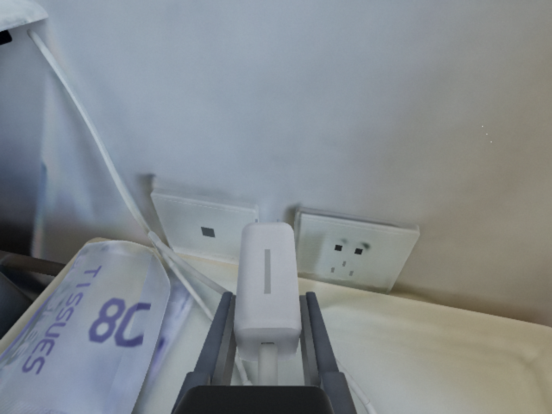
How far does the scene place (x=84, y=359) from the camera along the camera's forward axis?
0.534ft

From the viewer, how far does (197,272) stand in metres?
0.161

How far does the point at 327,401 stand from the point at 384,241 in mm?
176

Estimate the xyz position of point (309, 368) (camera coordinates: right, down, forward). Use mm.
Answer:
(11, 54, 98)

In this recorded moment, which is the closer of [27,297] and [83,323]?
[83,323]

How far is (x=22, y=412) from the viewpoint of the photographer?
0.150m

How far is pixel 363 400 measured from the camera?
0.436 ft

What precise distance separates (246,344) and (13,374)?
0.479 feet

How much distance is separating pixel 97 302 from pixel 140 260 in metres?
0.035

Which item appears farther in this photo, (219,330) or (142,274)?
(142,274)

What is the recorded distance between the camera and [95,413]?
0.153 m

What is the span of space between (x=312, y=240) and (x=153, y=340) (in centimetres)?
13.3

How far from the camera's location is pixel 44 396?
6.03 inches

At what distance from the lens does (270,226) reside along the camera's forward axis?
5.59 inches

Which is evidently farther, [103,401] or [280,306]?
[103,401]

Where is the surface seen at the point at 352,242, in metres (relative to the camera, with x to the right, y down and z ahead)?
(0.056, 0.026, 0.213)

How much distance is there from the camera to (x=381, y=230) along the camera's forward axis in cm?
19.9
